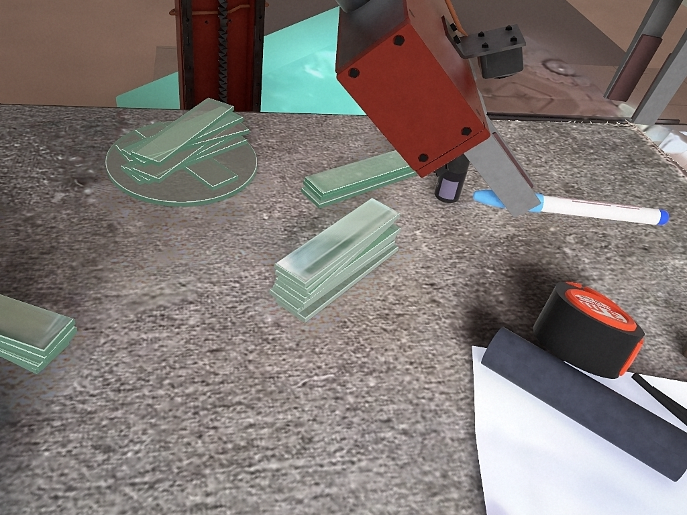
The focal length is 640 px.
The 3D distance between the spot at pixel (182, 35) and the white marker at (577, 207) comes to 786 millimetres.
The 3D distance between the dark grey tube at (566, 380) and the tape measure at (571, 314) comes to 44 millimetres.
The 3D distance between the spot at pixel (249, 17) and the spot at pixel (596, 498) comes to 927 millimetres.
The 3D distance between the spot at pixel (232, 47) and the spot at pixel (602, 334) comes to 876 millimetres.
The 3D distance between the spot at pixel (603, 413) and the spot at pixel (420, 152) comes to 217 millimetres.
